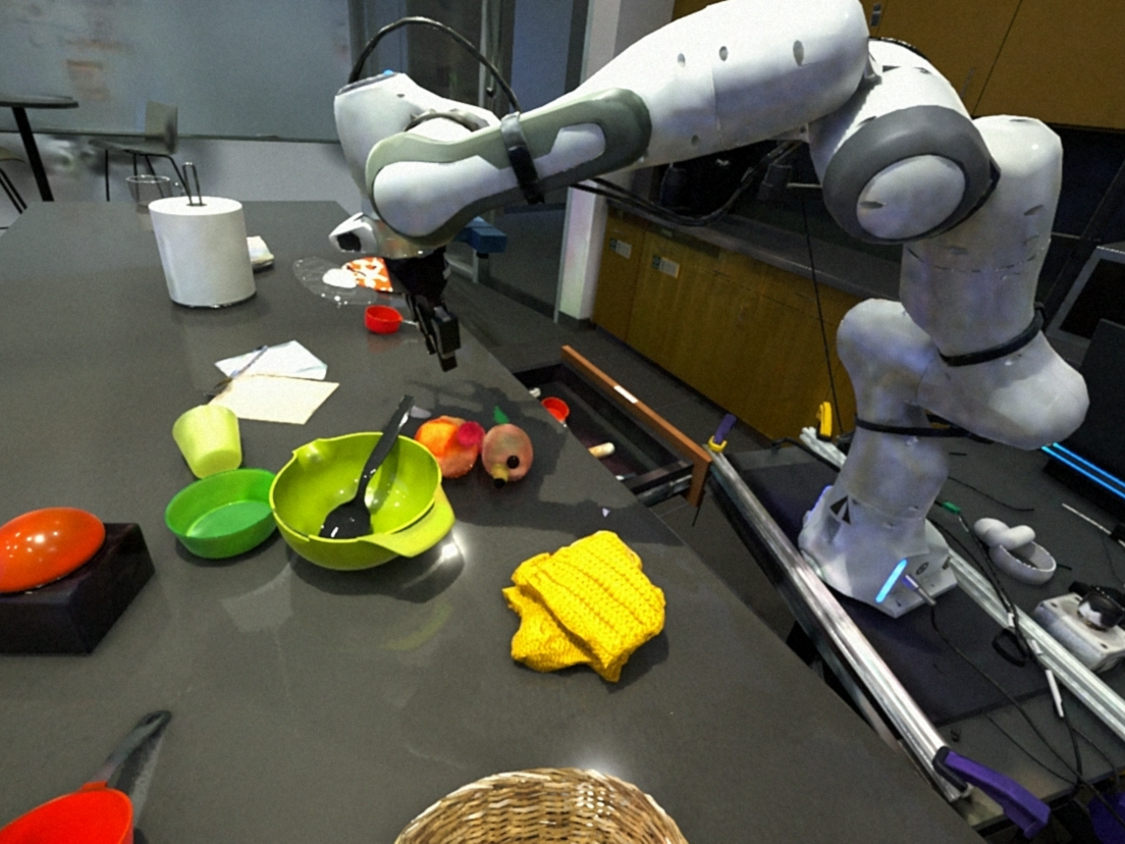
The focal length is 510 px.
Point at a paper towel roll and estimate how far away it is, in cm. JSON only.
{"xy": [216, 253], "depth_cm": 112.2}
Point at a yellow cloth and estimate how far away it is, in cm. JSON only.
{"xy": [601, 625], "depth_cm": 51.0}
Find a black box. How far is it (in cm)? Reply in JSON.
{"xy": [56, 577], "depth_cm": 46.4}
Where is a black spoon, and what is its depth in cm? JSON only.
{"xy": [341, 523], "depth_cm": 64.0}
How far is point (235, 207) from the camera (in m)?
1.151
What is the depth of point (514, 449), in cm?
74.3
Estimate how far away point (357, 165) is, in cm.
52.7
